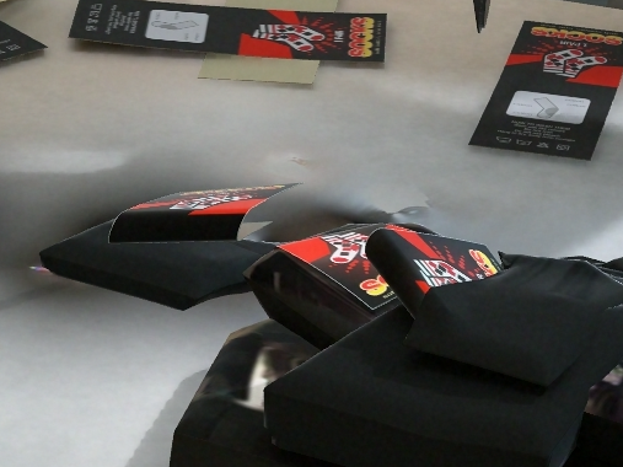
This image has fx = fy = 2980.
Need depth of pixel (479,451) from the camera. (Unit: m) 1.21
Let me know the depth of the sock tag at (556,70). (Unit: m) 1.68
What distance separates pixel (199,422) from the camera in m? 1.27
Is pixel (301,304) or is pixel (611,38) the farther one from the camera? pixel (611,38)
Camera-to-pixel (385,407) range in m? 1.23
For this image, determine the depth of pixel (559,293). (Unit: m) 1.29
Estimate, in the real 3D scene, the distance from the sock tag at (556,70) to pixel (559,293). (Unit: m) 0.41
